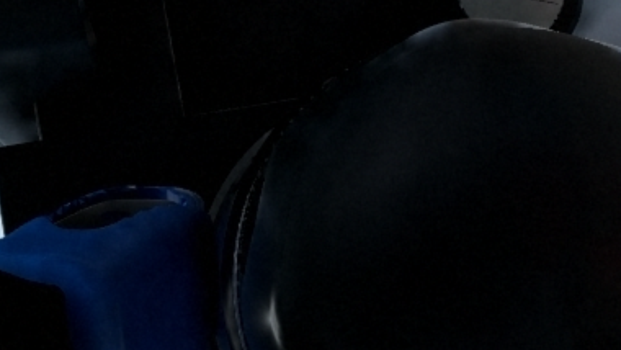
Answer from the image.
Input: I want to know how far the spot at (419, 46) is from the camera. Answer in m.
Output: 0.079m
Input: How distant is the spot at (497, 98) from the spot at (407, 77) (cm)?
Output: 0.7cm
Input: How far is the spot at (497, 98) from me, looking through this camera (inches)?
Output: 3.0in
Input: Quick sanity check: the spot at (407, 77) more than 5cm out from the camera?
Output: Yep
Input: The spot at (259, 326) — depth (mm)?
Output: 78mm
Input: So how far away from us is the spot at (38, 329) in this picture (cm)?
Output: 8.3cm
